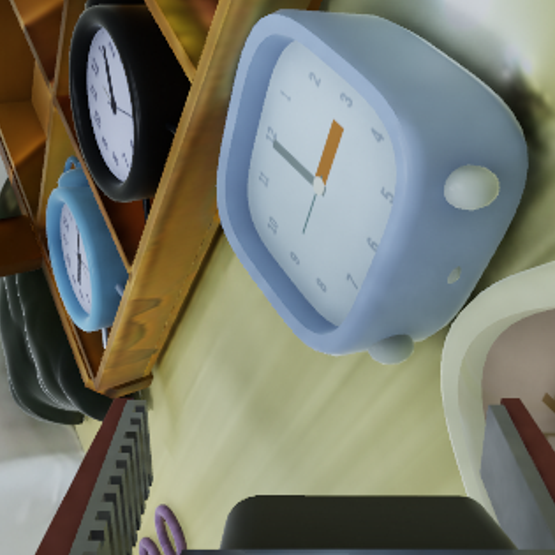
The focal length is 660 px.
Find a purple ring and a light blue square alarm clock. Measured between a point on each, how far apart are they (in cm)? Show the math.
Purple ring: at (162, 536), depth ≈ 47.6 cm
Light blue square alarm clock: at (390, 194), depth ≈ 17.2 cm
Offset in the image plane ≈ 26.1 cm
Depth offset = 47.6 - 17.2 = 30.4 cm
Total distance = √(offset in the image plane² + depth offset²) = √(26.1² + 30.4²) = 40.1 cm
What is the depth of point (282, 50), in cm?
19.9
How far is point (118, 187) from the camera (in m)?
0.299
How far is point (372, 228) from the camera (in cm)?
18.1
